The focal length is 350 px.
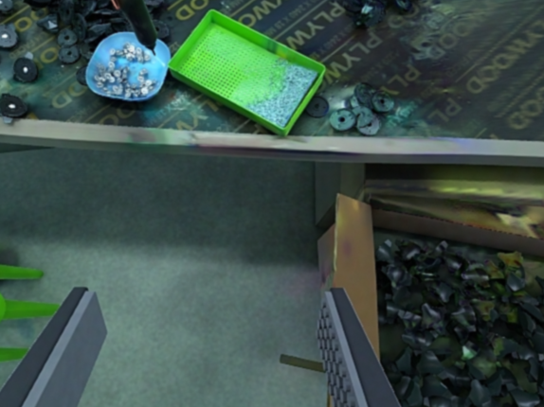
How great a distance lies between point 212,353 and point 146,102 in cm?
88.8

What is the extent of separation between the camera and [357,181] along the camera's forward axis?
0.770 m

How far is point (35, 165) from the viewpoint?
4.376ft

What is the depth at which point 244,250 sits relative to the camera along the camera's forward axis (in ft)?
4.233

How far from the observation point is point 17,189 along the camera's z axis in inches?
51.08

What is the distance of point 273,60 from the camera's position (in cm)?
66.8

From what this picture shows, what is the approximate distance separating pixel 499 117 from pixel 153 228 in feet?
3.566

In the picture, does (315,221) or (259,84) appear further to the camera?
(315,221)

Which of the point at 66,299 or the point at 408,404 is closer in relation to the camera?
the point at 66,299

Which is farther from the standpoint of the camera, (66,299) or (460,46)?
(460,46)

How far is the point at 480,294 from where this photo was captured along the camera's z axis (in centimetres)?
76.2

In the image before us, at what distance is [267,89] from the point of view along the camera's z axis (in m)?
0.648

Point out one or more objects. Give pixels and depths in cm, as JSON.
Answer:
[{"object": "green tray", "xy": [241, 47], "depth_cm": 67.2}, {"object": "silver inserts", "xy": [105, 75], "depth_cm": 63.9}, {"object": "blue bowl", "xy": [102, 52], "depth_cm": 64.4}]

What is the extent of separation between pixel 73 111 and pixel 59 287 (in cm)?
85.4

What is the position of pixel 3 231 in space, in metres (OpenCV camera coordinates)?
(-1.032, 0.107, 1.244)

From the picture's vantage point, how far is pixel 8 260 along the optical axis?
1212mm

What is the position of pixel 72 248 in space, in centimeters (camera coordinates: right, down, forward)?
(-75.5, 17.0, 124.4)

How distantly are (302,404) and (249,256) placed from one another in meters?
0.530
